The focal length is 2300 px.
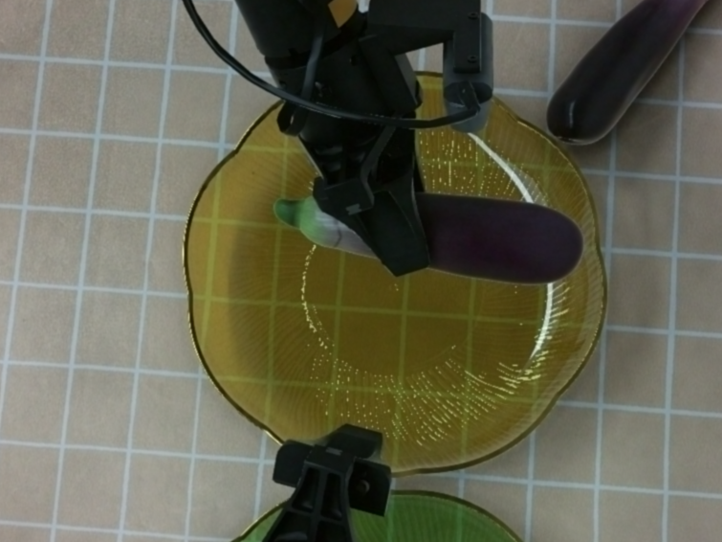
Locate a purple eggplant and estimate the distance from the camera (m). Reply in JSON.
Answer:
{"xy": [456, 227], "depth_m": 1.239}

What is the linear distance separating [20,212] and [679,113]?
407 millimetres

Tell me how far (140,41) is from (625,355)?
0.357m

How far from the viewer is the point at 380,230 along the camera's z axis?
4.037ft

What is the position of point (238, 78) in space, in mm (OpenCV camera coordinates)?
(-76, -119, 1424)

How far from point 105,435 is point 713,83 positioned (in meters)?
0.429

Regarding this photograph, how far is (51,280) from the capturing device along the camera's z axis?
138.7 centimetres

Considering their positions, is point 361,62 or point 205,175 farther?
point 205,175

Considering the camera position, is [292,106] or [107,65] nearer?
[292,106]

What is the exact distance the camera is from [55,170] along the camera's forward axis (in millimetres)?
1407

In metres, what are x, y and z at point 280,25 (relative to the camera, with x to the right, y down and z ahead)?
(-0.040, -0.124, 1.161)

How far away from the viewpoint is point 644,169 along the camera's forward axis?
140.5 centimetres

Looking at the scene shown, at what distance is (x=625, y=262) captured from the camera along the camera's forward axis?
1388mm

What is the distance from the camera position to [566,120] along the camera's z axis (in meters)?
1.372

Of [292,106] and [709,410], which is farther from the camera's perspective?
[709,410]

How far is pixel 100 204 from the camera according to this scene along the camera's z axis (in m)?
1.400

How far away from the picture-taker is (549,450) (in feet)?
4.447

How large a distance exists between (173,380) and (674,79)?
35.9cm
